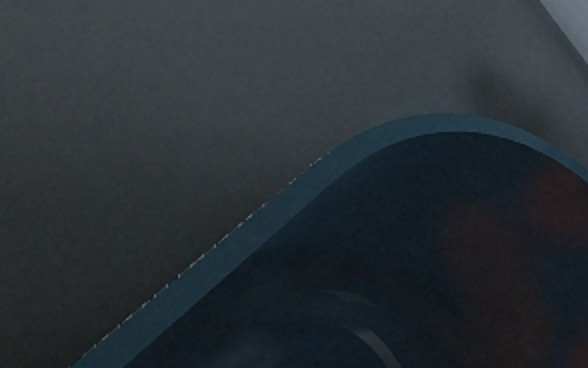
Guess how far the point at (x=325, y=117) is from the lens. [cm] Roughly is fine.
It's about 17 centimetres away.

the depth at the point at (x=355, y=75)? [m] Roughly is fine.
0.18 metres, roughly.

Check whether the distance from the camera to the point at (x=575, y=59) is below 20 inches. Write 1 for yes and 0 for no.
1

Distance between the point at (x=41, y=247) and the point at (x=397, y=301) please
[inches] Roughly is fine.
Roughly 3 inches.

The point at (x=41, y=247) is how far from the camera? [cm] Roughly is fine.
The depth is 13 centimetres.

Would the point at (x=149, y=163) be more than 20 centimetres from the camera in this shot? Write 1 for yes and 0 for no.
0

